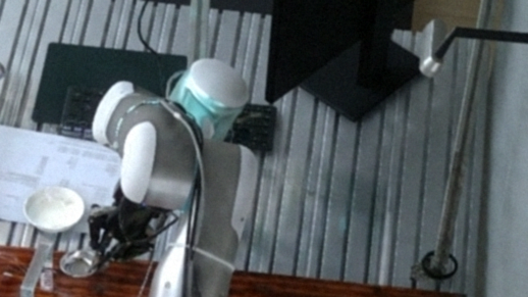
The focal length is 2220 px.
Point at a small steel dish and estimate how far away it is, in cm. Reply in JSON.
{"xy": [82, 260], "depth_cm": 363.8}
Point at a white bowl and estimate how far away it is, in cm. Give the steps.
Location: (44, 212)
Edges: (23, 209), (83, 209)
Apparent size = 83 - 23 = 60 px
Physical size ~ 10.0 cm
Depth = focal length * physical size / apparent size = 2220 * 10.0 / 60 = 370.0 cm
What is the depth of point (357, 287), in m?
3.67
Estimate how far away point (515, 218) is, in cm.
329.8
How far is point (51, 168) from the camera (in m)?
3.83
